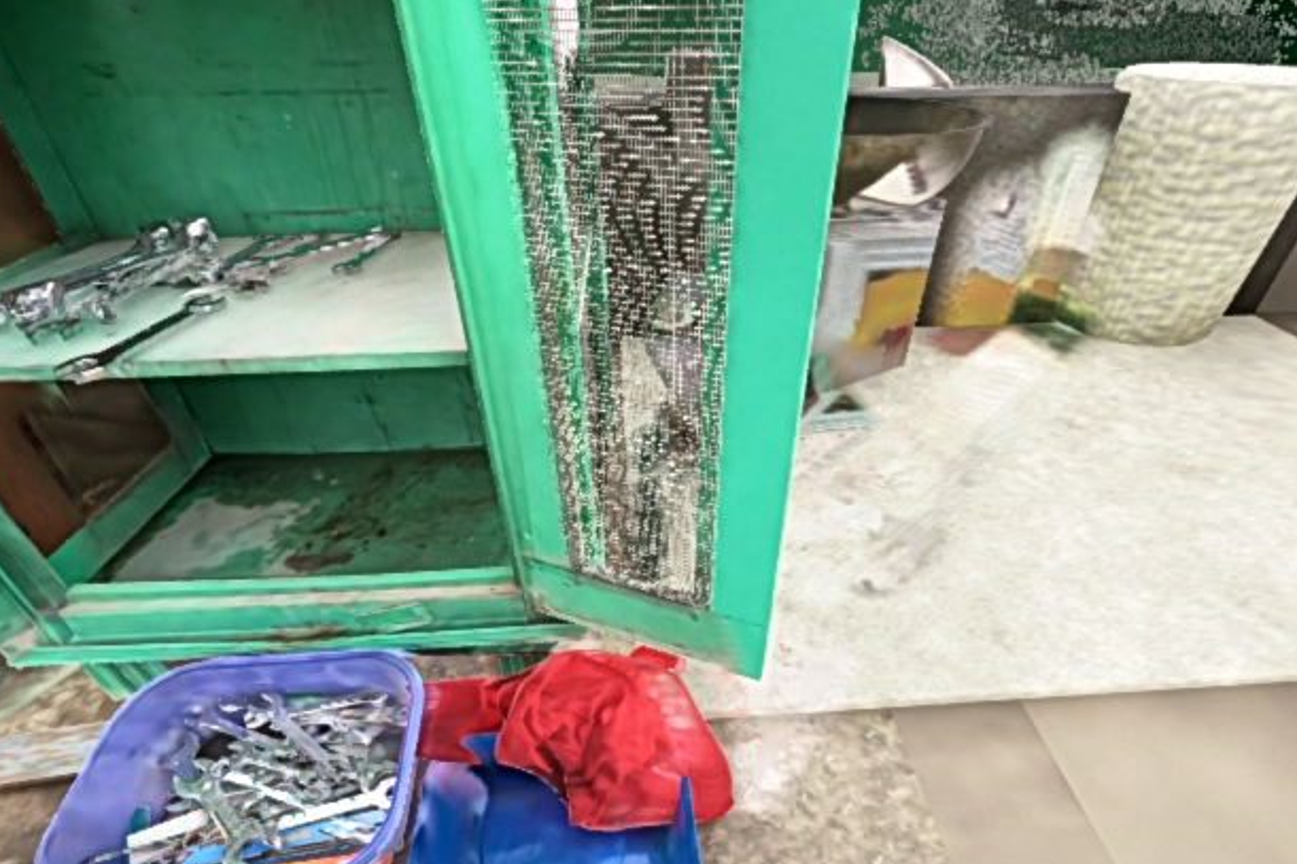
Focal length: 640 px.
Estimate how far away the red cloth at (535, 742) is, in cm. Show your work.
Real size ≈ 29.3 cm
Edges: (414, 749), (713, 733)
Size in the image = √((713 − 414)² + (749 − 733)²) = 299 px
Distance from the camera = focal length × real size ÷ size in the image = 640 × 29.3 ÷ 299 = 62.7 cm
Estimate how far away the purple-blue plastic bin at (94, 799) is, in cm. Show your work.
Real size ≈ 31.5 cm
Edges: (65, 797), (418, 762)
Size in the image = √((418 − 65)² + (797 − 762)²) = 355 px
Distance from the camera = focal length × real size ÷ size in the image = 640 × 31.5 ÷ 355 = 56.8 cm
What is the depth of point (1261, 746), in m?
0.712
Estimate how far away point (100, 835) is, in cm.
59.3
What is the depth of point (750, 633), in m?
0.556
